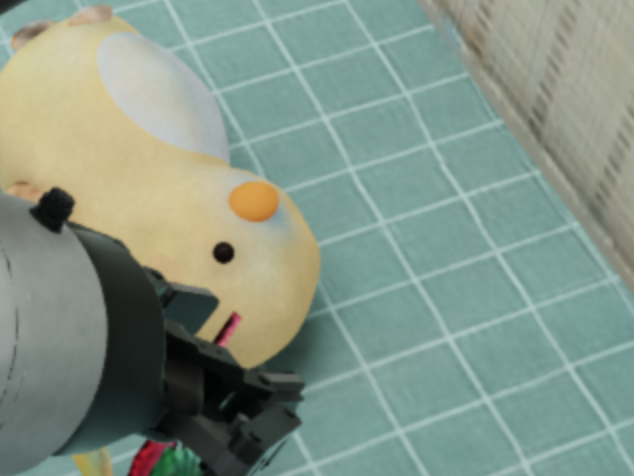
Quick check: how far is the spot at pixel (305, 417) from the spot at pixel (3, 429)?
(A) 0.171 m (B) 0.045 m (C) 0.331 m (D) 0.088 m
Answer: C
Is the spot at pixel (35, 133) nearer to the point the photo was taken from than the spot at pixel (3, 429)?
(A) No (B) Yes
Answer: A
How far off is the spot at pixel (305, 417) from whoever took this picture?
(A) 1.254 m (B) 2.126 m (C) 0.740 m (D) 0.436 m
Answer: C
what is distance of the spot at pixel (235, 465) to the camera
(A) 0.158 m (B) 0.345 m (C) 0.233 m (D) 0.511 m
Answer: D
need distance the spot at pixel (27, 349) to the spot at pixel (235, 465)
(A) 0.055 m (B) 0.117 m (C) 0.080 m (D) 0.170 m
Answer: B
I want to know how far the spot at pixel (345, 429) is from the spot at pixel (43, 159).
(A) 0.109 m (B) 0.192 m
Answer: B
